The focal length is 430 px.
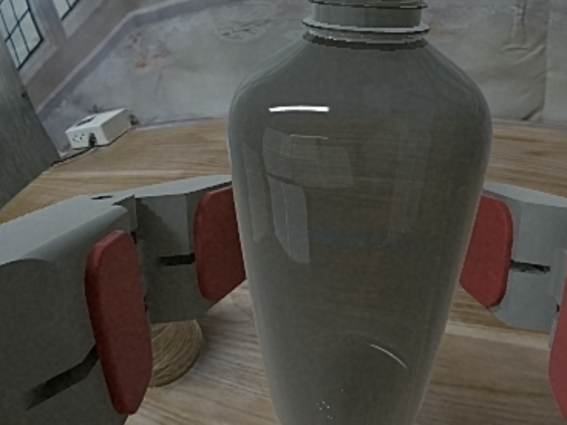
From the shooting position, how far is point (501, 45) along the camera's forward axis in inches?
16.93

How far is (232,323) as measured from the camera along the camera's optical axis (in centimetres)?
31.5

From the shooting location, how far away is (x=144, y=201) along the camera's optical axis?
104mm

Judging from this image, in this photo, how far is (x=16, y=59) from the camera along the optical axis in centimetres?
86.9

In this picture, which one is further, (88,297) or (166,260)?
(166,260)

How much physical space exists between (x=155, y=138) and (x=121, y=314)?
27.94 inches

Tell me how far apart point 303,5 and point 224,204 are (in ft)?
1.568

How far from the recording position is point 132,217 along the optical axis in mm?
97

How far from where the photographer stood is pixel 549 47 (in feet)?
1.326

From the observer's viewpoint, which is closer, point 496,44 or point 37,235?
point 37,235

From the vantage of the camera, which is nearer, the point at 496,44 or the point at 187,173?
the point at 496,44

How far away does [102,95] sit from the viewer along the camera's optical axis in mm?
845

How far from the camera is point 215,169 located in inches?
21.58

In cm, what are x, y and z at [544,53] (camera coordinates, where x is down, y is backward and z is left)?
(-19.9, -41.1, -29.1)

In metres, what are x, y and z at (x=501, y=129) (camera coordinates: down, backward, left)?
(-0.108, -0.461, -0.255)

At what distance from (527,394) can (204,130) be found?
604 mm

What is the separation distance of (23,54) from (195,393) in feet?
3.103
